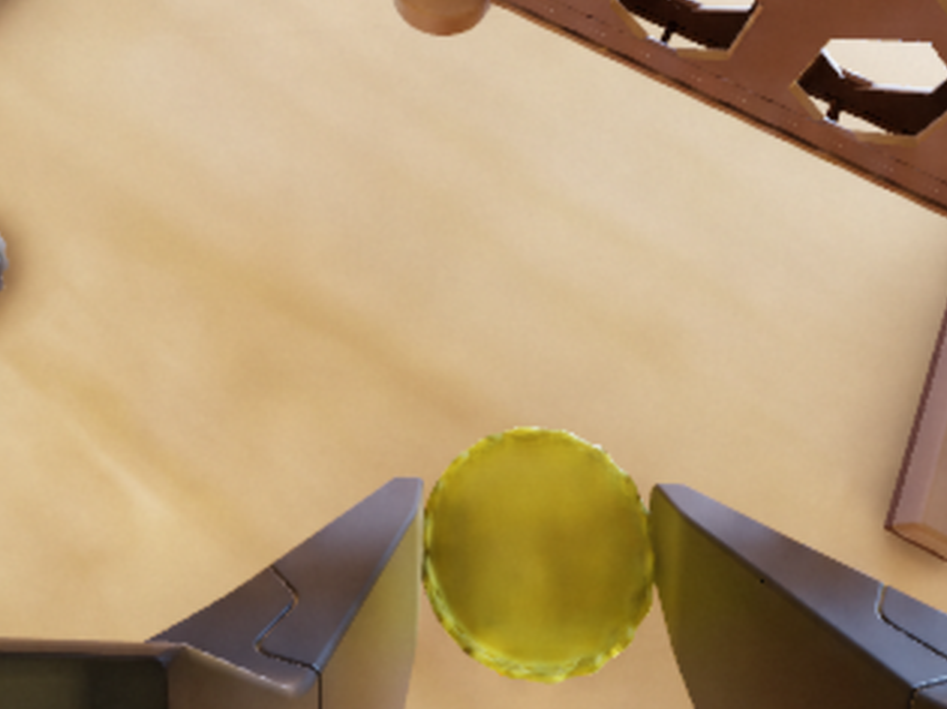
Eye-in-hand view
At what distance from the camera does the yellow disc at (x=524, y=548) appear? Reply in plain English. Answer: The scene depth at the yellow disc at (x=524, y=548) is 0.102m.
Width of the yellow disc at (x=524, y=548) greater than 0.01m? Answer: yes
